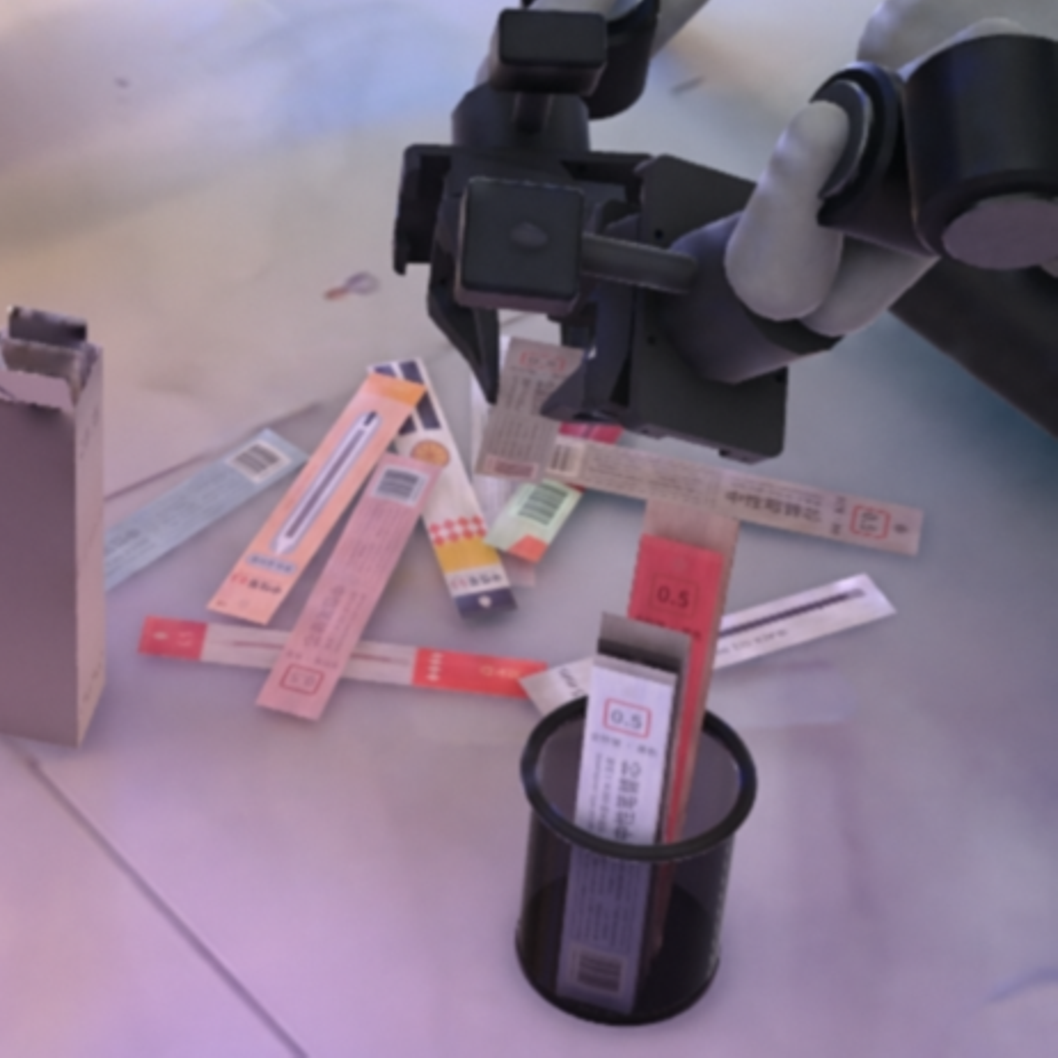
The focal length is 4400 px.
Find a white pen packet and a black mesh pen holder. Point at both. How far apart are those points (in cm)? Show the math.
White pen packet: at (633, 804), depth ≈ 165.5 cm
Black mesh pen holder: at (612, 917), depth ≈ 169.1 cm
Offset across the image ≈ 4.6 cm
Depth offset = 169.1 - 165.5 = 3.6 cm
Distance = √(offset across the image² + depth offset²) = √(4.6² + 3.6²) = 5.8 cm
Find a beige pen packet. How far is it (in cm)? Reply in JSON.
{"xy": [736, 488], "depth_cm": 196.3}
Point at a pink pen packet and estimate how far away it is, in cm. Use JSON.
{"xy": [335, 601], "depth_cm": 189.7}
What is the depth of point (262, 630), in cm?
189.0
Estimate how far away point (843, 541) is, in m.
1.95
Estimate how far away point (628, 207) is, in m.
1.61
